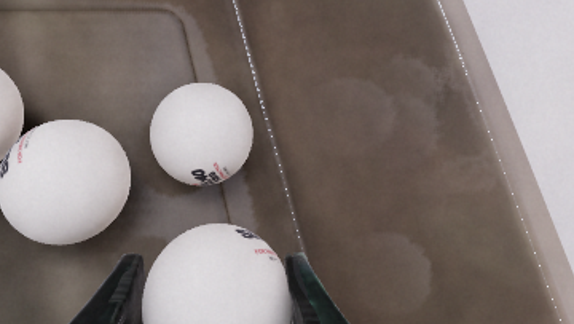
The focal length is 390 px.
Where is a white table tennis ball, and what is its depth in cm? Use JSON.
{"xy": [190, 312], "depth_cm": 8.8}
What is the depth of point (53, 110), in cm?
15.2
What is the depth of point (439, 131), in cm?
12.9
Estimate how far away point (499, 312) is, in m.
0.118
